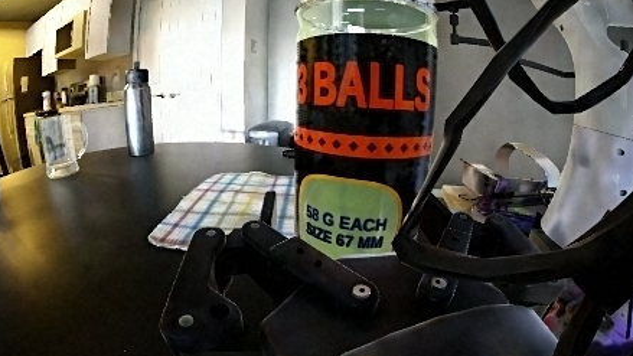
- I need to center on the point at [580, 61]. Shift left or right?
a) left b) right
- b)
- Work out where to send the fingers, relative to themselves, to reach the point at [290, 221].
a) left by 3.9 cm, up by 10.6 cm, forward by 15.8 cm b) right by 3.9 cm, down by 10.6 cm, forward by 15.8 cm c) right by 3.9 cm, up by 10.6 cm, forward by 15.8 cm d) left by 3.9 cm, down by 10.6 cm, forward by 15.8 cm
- d)
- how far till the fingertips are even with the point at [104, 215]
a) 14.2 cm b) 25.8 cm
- a)
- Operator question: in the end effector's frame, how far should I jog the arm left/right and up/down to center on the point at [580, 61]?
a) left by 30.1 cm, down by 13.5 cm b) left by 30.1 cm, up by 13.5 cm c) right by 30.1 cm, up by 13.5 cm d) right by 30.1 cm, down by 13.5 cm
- c)
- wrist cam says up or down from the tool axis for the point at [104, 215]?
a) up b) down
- b)
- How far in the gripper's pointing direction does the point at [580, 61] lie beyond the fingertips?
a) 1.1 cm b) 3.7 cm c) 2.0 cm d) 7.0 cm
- b)
